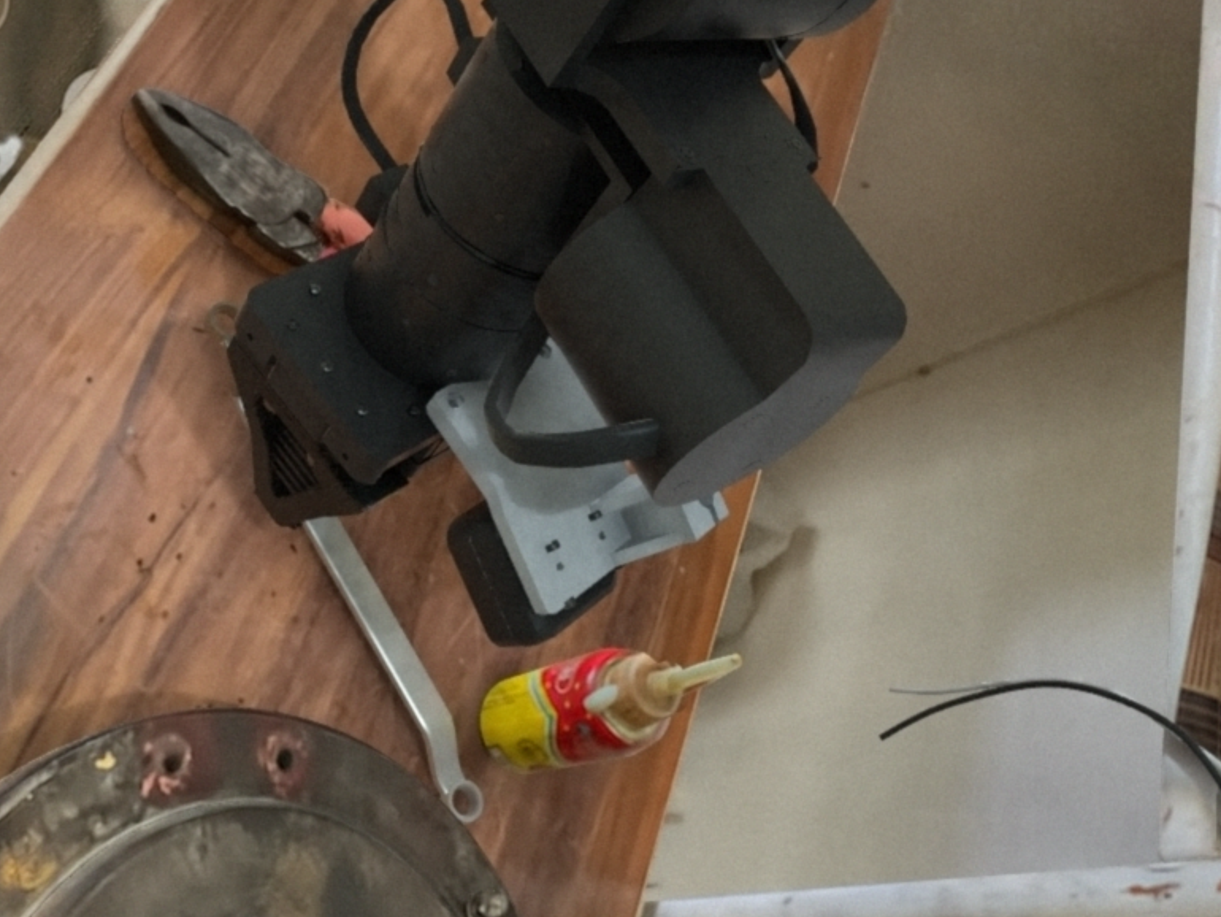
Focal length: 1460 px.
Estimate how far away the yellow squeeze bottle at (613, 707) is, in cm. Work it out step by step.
True span ≈ 3.7 cm
Edges: (603, 649), (623, 758)
Span in the image = sqrt((623 - 603)^2 + (758 - 649)^2) = 111 px
Depth = focal length * true span / span in the image = 1460 * 3.7 / 111 = 48.7 cm
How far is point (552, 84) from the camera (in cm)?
32.7
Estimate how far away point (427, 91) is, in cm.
64.2
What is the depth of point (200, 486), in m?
0.512
